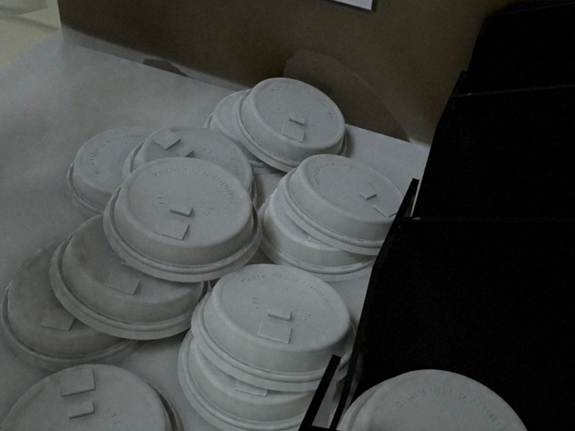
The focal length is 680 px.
[INFO] Euclidean the white lid at pixel (x=363, y=222)–the white lids at pixel (x=280, y=119): 10.6cm
[INFO] camera-to-white lids at pixel (x=280, y=119) distance: 44.3cm
[INFO] the white lid at pixel (x=363, y=222) depth value: 37.5cm
[INFO] farther one between the spot at (x=18, y=406) and the spot at (x=211, y=187): the spot at (x=211, y=187)
[INFO] depth excess of the spot at (x=359, y=16) over the spot at (x=213, y=367): 12.8cm
[INFO] the spot at (x=128, y=231) vs the spot at (x=234, y=117) farther: the spot at (x=234, y=117)
